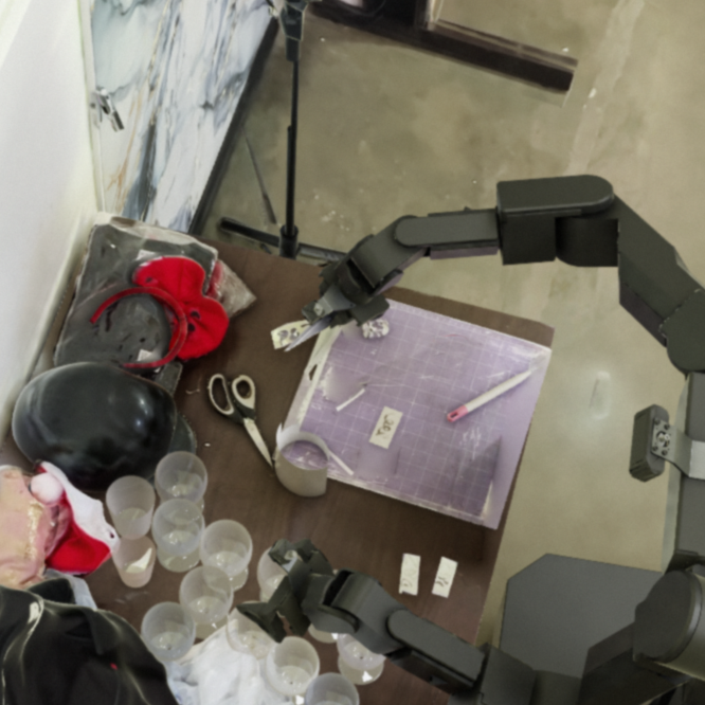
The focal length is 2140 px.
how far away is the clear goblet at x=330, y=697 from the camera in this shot 9.8 feet
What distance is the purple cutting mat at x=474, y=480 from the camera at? 10.6 feet
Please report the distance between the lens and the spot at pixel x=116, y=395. 10.3 feet
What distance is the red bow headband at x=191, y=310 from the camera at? 10.7 feet
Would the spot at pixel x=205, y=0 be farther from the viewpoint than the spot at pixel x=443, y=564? yes
